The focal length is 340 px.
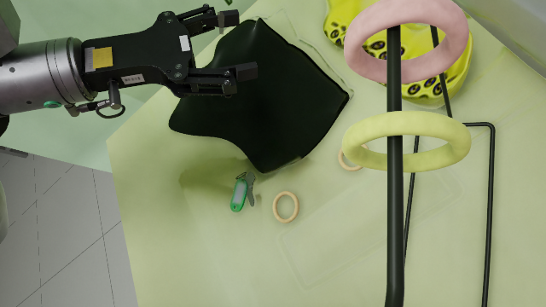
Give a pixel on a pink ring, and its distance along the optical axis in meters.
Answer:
[422,12], 0.103 meters

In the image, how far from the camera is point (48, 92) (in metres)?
0.286

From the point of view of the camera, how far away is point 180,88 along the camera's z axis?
309 millimetres

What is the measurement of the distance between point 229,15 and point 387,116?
29.2 cm

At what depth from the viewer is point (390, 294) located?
84 mm

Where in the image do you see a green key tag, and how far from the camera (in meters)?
(239, 188), 0.479 meters

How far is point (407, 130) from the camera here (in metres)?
0.092

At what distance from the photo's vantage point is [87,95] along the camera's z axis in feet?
0.990

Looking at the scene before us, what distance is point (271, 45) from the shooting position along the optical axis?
49.0cm

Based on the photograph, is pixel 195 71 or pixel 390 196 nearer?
pixel 390 196

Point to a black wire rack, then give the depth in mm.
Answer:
[393,224], 89 mm

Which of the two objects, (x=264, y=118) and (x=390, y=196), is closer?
(x=390, y=196)

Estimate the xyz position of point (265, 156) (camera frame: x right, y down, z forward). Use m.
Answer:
(-0.010, 0.004, 0.464)

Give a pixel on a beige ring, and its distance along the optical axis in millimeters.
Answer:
[275, 203], 441 millimeters

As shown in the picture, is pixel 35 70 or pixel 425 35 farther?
pixel 425 35

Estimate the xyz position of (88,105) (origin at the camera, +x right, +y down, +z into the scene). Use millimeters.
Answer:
(-186, -49, 340)

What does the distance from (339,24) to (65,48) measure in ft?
1.081

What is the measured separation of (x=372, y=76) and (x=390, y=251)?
75 mm

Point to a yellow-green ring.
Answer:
(406, 120)

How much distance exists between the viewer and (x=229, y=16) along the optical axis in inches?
13.58

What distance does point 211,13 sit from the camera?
1.126ft

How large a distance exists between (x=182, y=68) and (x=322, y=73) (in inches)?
8.38
